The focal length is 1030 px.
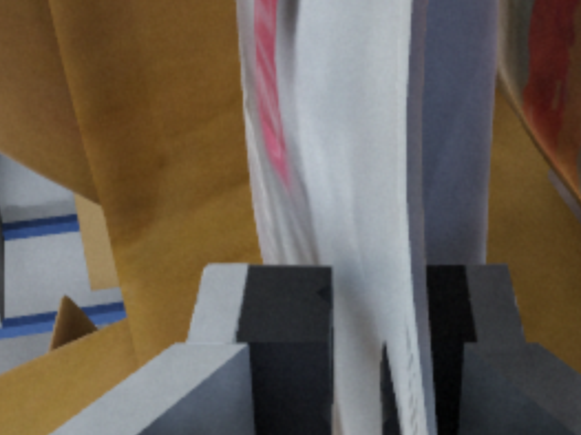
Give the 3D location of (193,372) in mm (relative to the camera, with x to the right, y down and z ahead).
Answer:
(-9, 15, 100)

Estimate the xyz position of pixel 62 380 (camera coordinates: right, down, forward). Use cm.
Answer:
(-7.7, 5.6, 35.7)

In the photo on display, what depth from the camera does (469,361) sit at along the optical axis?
103 mm

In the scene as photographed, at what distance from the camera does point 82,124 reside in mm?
357

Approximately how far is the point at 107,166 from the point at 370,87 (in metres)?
0.299

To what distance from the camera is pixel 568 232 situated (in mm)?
389

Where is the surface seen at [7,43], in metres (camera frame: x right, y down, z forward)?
(-0.094, -0.058, 0.356)

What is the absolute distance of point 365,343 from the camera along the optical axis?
0.123 m

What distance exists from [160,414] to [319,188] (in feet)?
0.099

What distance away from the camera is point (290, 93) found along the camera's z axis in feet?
0.353

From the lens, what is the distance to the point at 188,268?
381 millimetres

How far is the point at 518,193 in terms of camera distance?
1.338 feet

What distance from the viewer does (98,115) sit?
358mm

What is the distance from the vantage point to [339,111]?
94 mm
